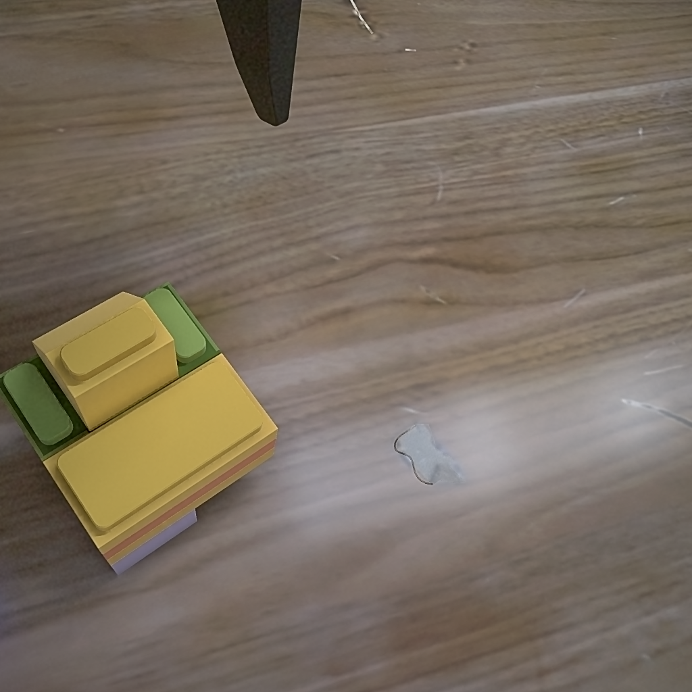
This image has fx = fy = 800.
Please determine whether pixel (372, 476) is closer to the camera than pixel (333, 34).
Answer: yep
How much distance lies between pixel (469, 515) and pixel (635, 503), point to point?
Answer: Measured point to point, pixel (469, 515) and pixel (635, 503) are 0.067 metres apart.
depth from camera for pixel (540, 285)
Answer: The scene depth at pixel (540, 285) is 0.349 metres.
